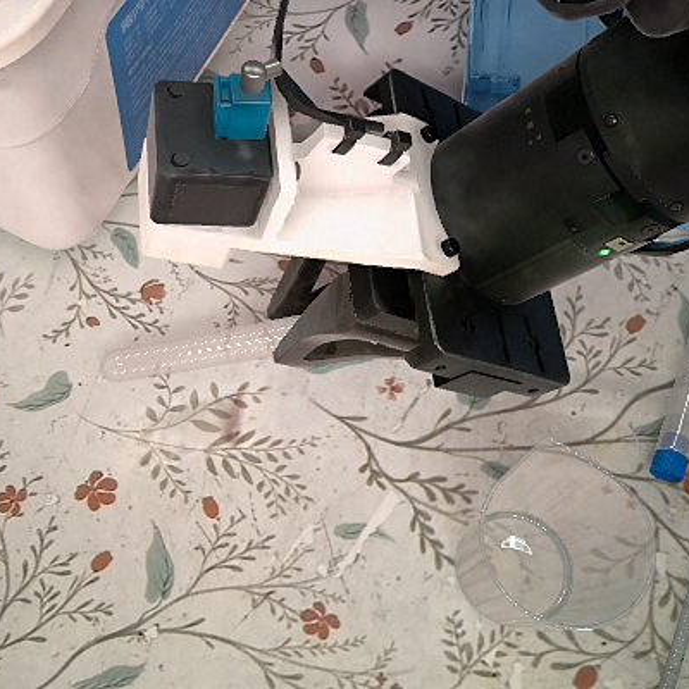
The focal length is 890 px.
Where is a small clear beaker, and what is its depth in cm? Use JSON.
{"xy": [531, 527], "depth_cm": 35.8}
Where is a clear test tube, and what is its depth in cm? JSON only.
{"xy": [259, 343], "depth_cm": 35.1}
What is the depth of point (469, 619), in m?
0.347
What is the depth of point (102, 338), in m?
0.397
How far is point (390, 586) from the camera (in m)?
0.353
